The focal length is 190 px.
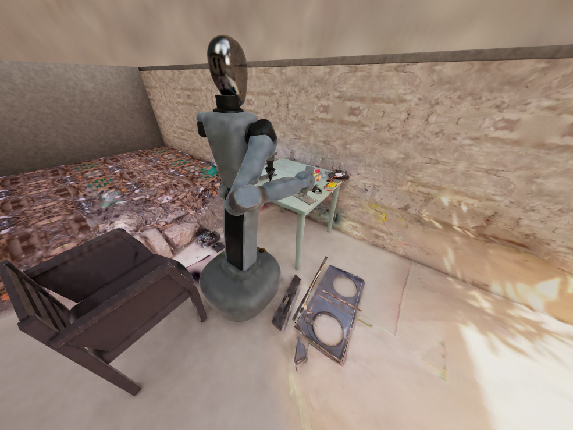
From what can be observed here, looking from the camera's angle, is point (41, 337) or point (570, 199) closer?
point (41, 337)

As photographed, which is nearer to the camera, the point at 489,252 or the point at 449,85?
the point at 449,85

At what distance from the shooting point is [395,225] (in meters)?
1.858

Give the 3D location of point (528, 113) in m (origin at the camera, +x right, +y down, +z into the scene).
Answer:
(1.383, -0.578, 1.116)

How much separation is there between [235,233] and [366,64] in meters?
1.548

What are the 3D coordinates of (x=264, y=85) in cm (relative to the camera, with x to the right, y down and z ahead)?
(-22.2, -133.1, 196.3)

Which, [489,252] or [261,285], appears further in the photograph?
[489,252]

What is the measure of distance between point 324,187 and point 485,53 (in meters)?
1.162

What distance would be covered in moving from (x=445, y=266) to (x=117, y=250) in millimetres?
2603

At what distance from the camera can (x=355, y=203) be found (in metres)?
1.988

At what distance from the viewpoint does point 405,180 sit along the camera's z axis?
5.324 ft

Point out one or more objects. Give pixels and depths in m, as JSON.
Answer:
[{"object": "dark brown armchair", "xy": [125, 294], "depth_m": 0.781}]

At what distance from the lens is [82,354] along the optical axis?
73.6 centimetres

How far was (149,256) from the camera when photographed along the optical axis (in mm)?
1318

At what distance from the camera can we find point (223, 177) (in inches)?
40.45

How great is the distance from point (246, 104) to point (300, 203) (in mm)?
1540

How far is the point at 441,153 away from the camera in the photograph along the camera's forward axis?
1.414m

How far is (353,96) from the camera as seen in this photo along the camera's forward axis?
1.561 m
